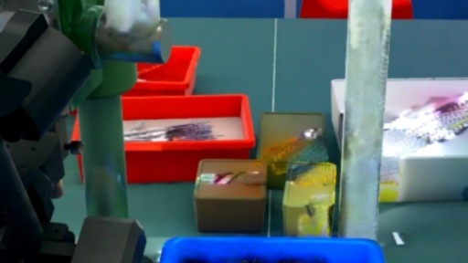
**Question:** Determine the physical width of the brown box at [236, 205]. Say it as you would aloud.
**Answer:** Seventy-six millimetres.

